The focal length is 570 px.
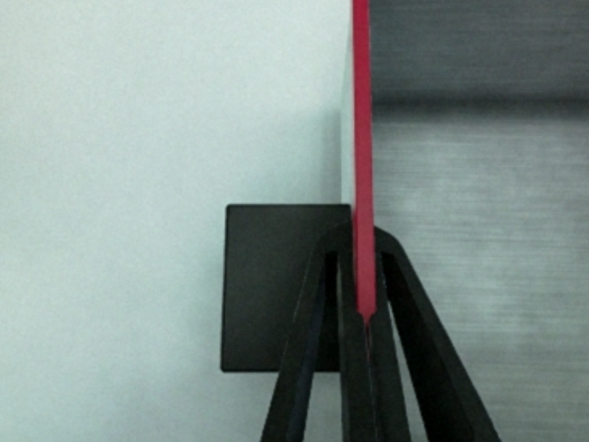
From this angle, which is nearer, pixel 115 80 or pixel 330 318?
pixel 330 318

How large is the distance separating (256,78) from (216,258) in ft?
0.196

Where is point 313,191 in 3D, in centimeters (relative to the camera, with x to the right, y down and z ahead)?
(0.6, -0.9, 17.9)

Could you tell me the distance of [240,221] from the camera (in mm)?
125

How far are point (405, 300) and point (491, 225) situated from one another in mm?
75

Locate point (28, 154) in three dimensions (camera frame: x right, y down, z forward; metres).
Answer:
(-0.085, -0.021, 0.187)

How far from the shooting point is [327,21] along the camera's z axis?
0.619 feet

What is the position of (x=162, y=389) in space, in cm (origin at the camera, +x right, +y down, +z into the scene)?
(-3.8, 4.9, 17.1)

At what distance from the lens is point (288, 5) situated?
191mm

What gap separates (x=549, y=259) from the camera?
16.1cm

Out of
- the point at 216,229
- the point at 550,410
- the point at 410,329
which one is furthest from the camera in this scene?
the point at 216,229

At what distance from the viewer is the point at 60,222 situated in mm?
182

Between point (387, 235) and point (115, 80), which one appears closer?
point (387, 235)

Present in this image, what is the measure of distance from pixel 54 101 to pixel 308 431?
13.2 centimetres

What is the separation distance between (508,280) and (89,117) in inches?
5.49

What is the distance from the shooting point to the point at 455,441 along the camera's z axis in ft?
0.260

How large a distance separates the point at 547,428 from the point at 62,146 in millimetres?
166

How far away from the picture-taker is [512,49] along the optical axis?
5.49 inches

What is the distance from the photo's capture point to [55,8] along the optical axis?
0.644 feet

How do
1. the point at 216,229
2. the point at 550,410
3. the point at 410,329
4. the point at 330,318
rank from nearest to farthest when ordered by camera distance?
the point at 410,329 → the point at 330,318 → the point at 550,410 → the point at 216,229

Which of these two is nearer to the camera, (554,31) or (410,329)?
(410,329)

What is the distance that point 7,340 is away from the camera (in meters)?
0.177

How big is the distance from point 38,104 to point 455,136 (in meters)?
0.134
